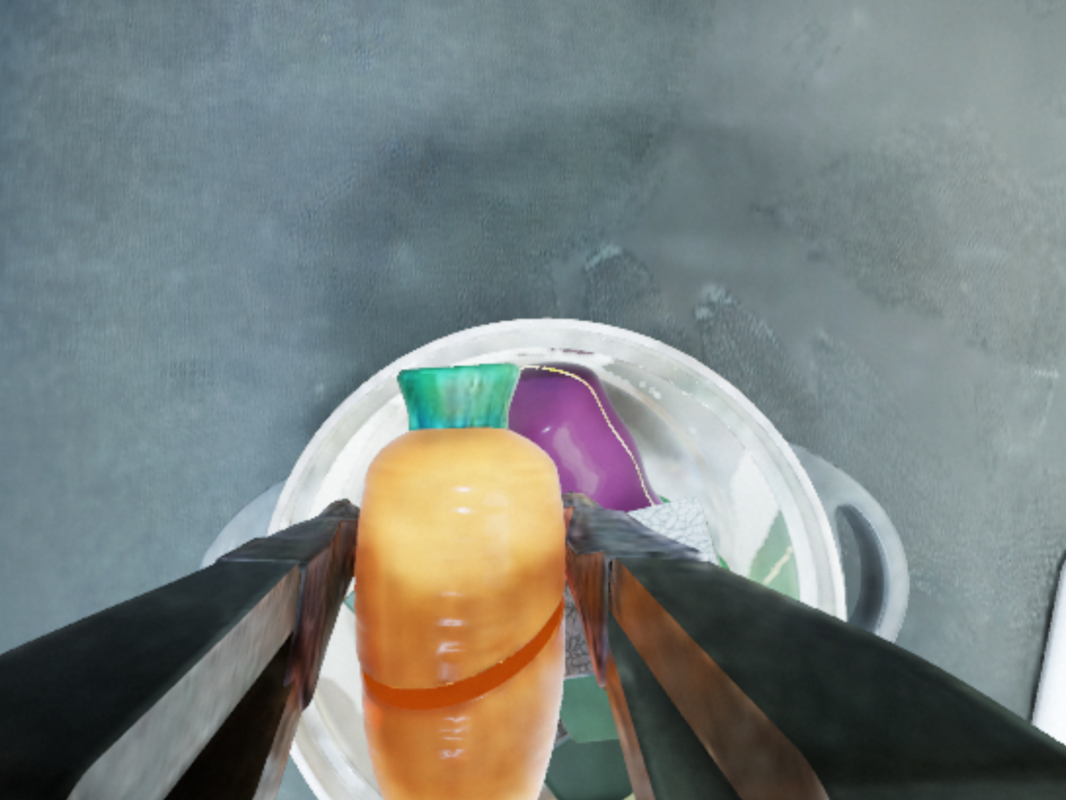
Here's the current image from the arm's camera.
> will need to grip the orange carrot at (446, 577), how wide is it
32 millimeters
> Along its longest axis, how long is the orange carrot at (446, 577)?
45 millimeters
